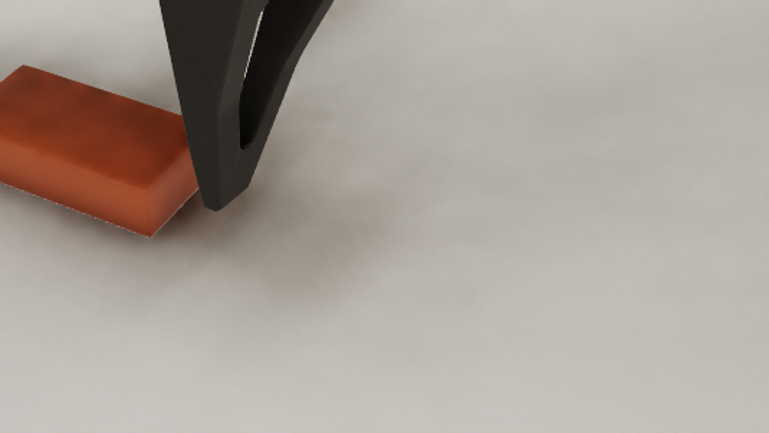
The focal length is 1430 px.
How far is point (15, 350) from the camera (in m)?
0.31
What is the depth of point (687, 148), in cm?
35.6
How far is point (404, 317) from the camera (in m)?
0.31
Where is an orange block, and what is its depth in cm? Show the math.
Position in the image: (6, 130)
Edges: (57, 204), (100, 89)
Apparent size = sqrt((100 - 57)**2 + (204 - 89)**2) = 123 px
True size ~ 3.2 cm
Depth = focal length * true size / apparent size = 1430 * 3.2 / 123 = 37.2 cm
